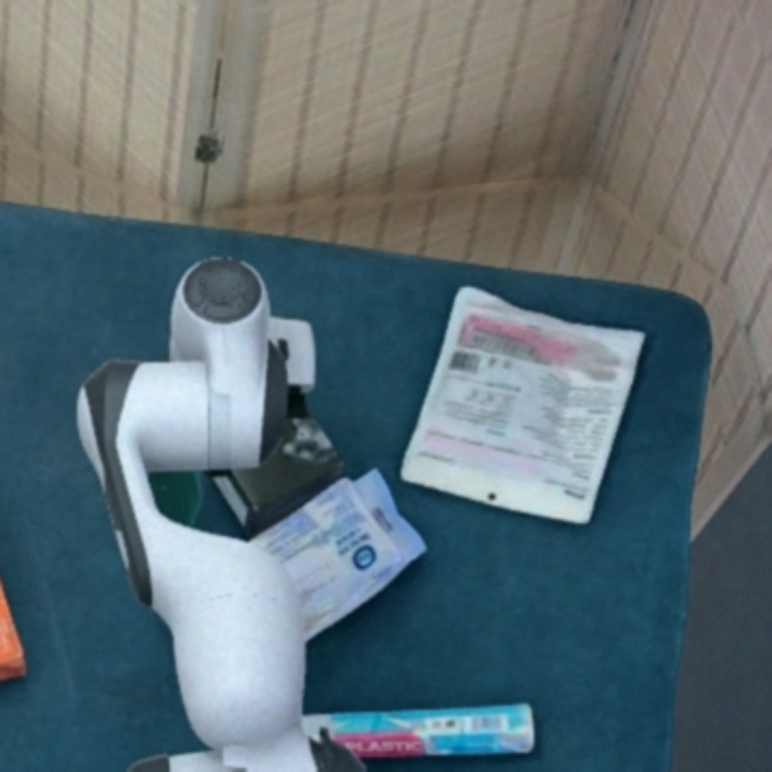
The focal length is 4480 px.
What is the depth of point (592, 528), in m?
4.58
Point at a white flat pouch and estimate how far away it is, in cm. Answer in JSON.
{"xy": [562, 397], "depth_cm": 461.2}
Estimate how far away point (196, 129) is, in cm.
460.6
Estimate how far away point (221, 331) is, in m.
3.90
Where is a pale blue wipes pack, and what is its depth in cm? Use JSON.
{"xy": [365, 528], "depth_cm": 449.5}
